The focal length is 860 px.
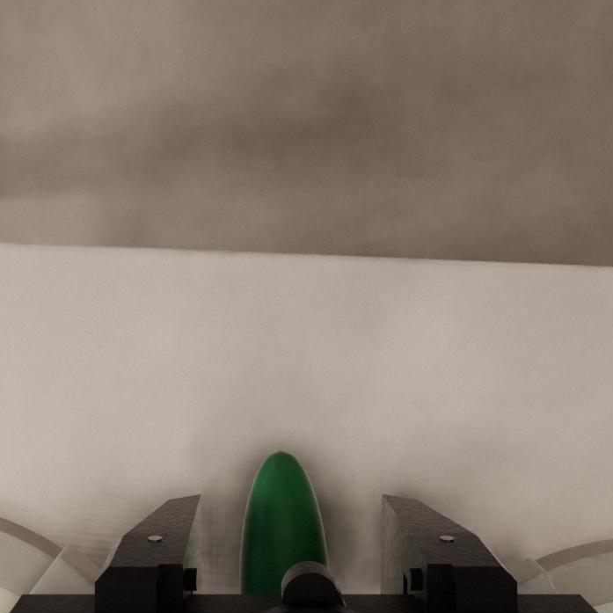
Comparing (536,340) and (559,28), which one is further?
(559,28)

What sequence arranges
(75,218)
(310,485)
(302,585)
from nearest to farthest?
(302,585), (310,485), (75,218)

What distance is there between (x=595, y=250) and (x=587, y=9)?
8.67 inches

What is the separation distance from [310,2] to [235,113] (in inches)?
4.80

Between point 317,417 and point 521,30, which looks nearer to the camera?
point 317,417

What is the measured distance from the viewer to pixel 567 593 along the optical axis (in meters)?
0.197

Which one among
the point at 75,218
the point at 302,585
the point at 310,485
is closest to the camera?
the point at 302,585

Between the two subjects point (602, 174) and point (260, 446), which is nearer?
point (260, 446)

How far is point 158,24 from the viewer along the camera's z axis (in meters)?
0.783

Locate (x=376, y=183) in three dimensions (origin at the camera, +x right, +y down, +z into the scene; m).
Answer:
(0.064, -0.113, 0.802)

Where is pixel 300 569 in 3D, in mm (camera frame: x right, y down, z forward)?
(-1, 40, 128)

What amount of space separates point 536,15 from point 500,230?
0.651 feet

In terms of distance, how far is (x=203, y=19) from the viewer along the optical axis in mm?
786

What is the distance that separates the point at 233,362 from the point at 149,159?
62.0 centimetres

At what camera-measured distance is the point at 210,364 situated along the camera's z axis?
196 mm

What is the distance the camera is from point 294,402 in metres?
0.197

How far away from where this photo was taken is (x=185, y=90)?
786 millimetres

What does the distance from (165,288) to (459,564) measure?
3.58 inches

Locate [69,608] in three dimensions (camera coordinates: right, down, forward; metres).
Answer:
(-0.041, 0.052, 0.143)

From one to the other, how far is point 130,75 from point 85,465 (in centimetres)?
64.8

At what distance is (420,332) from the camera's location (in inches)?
7.84

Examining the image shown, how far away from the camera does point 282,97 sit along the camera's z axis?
0.793 metres

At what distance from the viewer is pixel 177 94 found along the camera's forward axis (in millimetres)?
786
